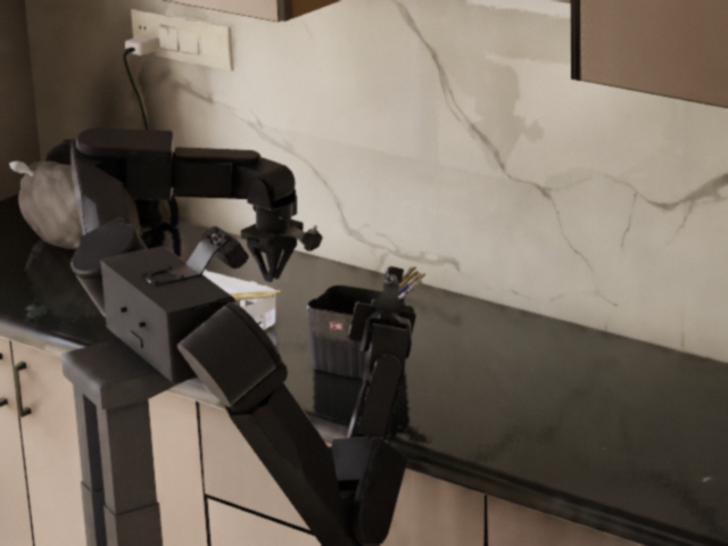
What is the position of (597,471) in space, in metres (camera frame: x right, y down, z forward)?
(0.365, 0.310, 3.669)

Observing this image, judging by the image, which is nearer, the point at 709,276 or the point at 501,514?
the point at 501,514

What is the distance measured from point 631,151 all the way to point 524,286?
1.237 ft

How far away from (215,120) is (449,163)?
1.893 ft

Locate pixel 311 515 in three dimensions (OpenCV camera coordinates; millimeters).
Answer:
(-81, 372, 3603)

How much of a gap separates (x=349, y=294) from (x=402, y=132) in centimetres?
38.2

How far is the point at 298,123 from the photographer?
448.1 cm

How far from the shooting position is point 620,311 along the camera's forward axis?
13.557 feet

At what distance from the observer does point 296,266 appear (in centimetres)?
451.6

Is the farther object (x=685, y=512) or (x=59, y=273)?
(x=59, y=273)

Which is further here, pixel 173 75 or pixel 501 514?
pixel 173 75

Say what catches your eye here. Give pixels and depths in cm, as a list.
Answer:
- wall switch panel (191, 40): 457.8 cm

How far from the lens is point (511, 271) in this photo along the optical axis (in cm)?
426.3

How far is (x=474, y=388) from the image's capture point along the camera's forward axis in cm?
397.1

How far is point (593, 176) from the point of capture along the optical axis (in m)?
4.075

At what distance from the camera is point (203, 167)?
409.0cm

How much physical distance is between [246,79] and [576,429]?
1.114 metres

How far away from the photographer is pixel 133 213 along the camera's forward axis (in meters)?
3.924
